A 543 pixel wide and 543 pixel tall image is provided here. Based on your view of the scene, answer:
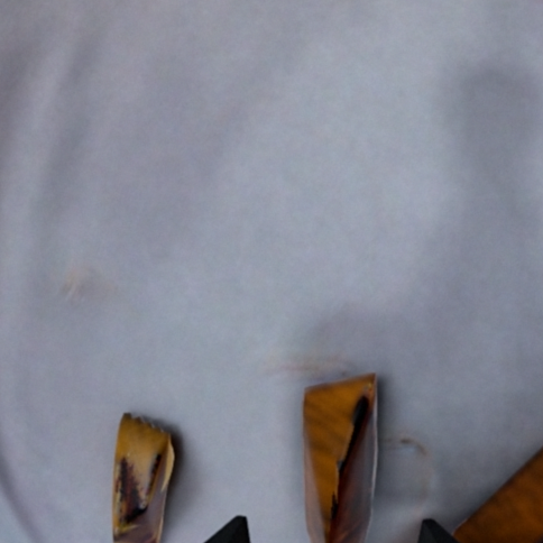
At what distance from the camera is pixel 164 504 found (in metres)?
0.145

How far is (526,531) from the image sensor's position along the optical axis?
3.88 inches

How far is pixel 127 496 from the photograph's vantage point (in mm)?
124

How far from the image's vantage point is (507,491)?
11.6cm

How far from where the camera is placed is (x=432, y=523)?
0.080 metres

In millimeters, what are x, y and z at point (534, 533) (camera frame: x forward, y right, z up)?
(96, 92, -87)

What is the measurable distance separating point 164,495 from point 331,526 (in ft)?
0.249

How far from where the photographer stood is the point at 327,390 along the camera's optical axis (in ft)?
0.405

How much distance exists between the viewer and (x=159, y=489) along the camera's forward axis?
0.431ft

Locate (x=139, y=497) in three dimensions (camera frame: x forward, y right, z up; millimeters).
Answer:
(120, -49, -77)

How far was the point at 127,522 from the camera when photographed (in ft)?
0.394
